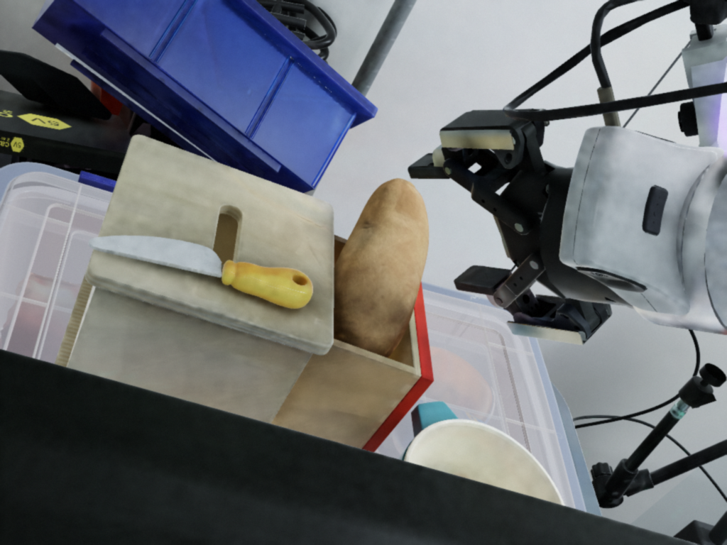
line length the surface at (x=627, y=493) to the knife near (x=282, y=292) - 0.71 m
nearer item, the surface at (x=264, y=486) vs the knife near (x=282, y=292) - the surface at (x=264, y=486)
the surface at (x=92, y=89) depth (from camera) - 1.02 m
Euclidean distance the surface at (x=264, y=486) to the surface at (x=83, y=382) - 0.06 m
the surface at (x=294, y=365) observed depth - 0.54 m
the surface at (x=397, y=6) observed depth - 1.13 m
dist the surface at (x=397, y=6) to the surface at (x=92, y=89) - 0.39 m
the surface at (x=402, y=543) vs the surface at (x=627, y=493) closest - the surface at (x=402, y=543)
